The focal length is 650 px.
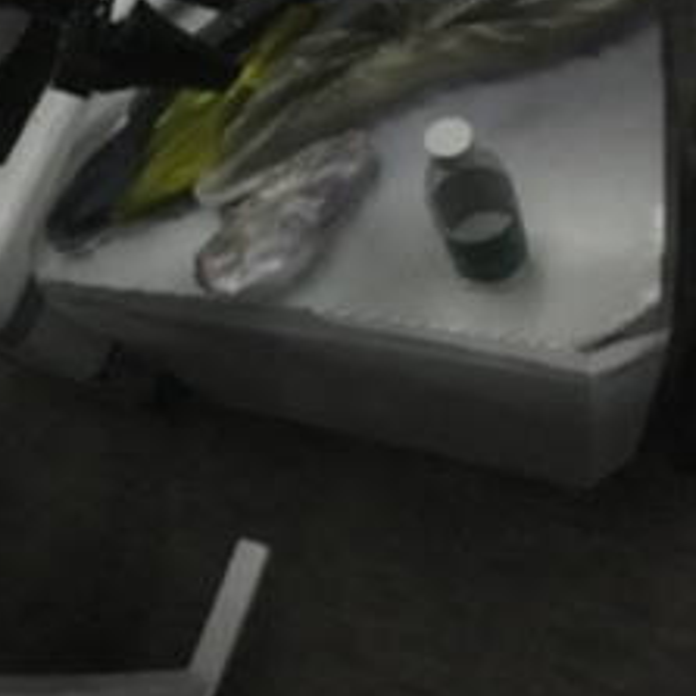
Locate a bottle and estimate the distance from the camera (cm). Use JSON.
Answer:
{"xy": [469, 182], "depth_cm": 39.1}

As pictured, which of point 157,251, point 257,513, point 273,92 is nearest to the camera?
point 273,92

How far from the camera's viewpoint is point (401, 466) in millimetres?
1062

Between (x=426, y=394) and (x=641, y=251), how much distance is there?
272mm

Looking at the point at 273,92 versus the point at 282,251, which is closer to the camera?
the point at 282,251

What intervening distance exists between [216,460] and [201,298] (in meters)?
0.642

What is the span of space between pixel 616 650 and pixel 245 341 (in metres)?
0.698

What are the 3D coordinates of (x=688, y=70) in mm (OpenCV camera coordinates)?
(718, -561, 1131)

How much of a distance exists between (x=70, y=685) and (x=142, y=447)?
1.991 feet

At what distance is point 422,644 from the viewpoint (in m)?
0.935

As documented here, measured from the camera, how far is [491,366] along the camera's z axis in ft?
1.710

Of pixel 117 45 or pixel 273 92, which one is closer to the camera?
pixel 117 45

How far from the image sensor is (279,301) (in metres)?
0.574

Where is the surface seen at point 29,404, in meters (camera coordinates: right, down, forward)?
(-0.771, 0.132, 1.433)

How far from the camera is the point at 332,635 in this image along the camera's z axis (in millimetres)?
987

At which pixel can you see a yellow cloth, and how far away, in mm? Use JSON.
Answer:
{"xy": [148, 198], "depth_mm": 642}

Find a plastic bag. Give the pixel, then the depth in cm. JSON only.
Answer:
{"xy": [319, 70], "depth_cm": 58.6}

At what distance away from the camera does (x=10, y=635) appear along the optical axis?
1200 millimetres

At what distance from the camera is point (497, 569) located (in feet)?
3.094

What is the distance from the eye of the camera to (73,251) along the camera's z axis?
71.1cm
